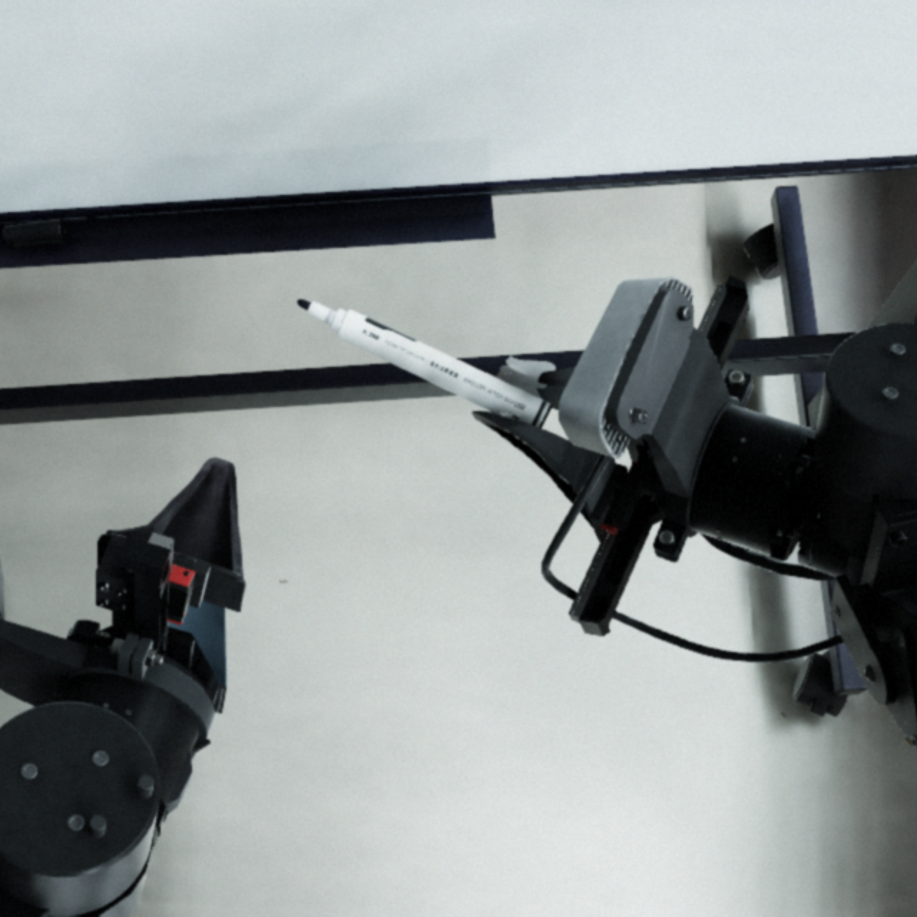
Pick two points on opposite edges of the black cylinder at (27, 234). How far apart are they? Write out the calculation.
Real span ≈ 3.9 cm
Opposite edges: (4, 238), (65, 230)
Span in the image = √((65 − 4)² + (238 − 230)²) = 62 px
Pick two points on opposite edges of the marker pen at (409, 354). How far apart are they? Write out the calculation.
Real span ≈ 13.0 cm
Opposite edges: (296, 301), (545, 419)
Span in the image = √((545 − 296)² + (419 − 301)²) = 276 px
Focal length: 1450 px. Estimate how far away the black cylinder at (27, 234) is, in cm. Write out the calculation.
Distance = focal length × real span ÷ span in the image = 1450 × 3.9 ÷ 62 = 91.2 cm
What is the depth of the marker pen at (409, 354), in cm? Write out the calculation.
Distance = focal length × real span ÷ span in the image = 1450 × 13.0 ÷ 276 = 68.3 cm
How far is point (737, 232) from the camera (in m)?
1.596
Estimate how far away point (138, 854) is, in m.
0.479
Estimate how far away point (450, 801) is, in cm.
143.6
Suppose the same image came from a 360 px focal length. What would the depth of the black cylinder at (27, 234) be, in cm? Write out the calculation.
Distance = focal length × real span ÷ span in the image = 360 × 3.9 ÷ 62 = 22.6 cm
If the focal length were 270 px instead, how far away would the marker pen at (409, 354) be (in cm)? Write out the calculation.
Distance = focal length × real span ÷ span in the image = 270 × 13.0 ÷ 276 = 12.7 cm
